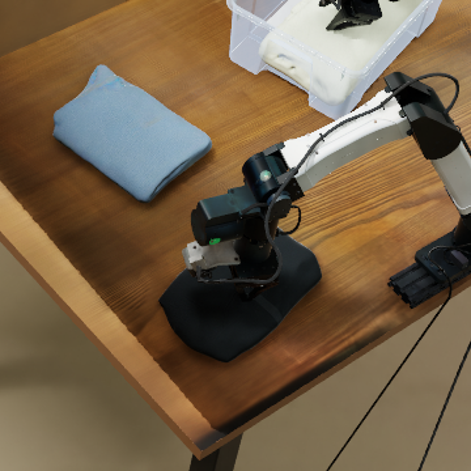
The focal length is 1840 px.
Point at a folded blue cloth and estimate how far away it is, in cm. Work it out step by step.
Location: (152, 152)
Edge pixels: (77, 96), (180, 173)
Span in the image = √((180 - 77)² + (173 - 96)²) = 129 px
Real span ≈ 22.3 cm
Distance = focal length · real span / span in the image = 1840 · 22.3 / 129 = 318.1 cm
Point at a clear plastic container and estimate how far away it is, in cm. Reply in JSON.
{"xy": [334, 93], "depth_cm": 311.4}
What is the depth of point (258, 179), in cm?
259.8
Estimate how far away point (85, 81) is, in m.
3.117
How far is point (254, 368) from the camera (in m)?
2.800
